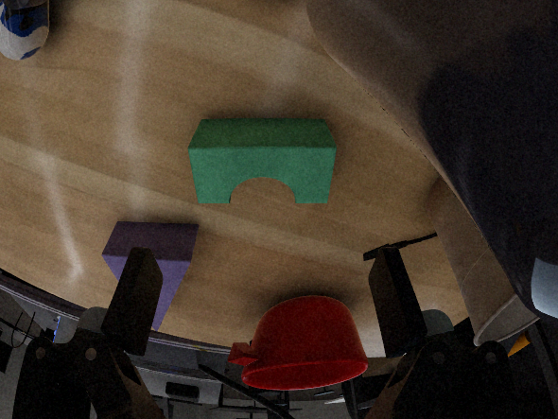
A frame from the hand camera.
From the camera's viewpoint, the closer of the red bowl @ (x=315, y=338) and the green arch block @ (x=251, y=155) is the green arch block.
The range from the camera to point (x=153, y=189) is 186 millimeters.
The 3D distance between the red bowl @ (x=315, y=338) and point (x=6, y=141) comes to 329 millimeters.
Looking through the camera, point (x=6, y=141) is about 143 millimeters away.
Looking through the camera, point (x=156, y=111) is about 146 millimeters away.
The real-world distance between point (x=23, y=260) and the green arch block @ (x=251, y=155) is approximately 376 millimeters.
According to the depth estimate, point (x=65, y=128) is 145 millimeters from the camera.
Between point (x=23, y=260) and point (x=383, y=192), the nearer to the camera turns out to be point (x=383, y=192).
